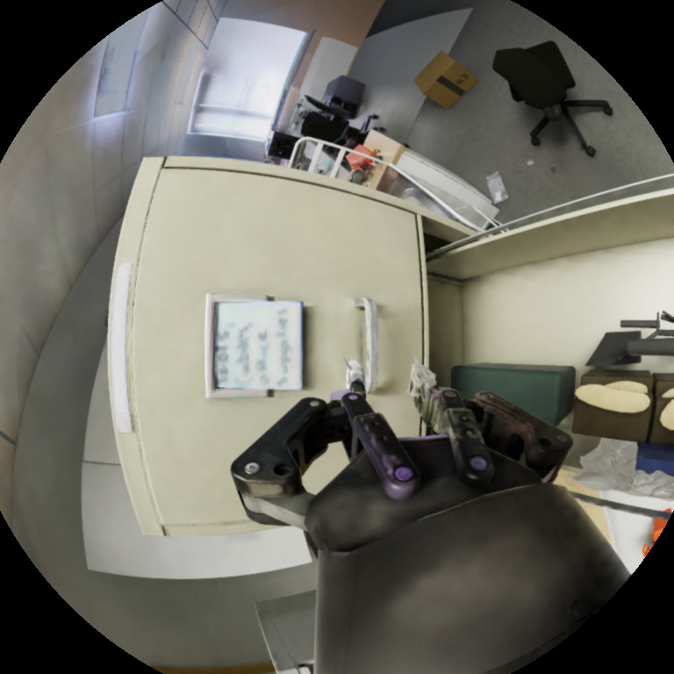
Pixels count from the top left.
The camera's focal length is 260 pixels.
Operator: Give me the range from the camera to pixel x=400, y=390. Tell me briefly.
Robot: From the lens, pixel x=400, y=390 is about 28.6 centimetres away.
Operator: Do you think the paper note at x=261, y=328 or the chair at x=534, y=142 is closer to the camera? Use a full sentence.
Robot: Looking at the paper note at x=261, y=328 and the chair at x=534, y=142, the camera sits closer to the paper note.
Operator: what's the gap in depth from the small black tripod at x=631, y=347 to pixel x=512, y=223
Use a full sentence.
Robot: The distance from the camera to pixel x=512, y=223 minus the distance to the small black tripod at x=631, y=347 comes out to 10.0 centimetres.
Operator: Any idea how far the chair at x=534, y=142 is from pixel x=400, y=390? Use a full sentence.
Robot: Going straight from the chair at x=534, y=142 to pixel x=400, y=390 covers 186.2 centimetres.
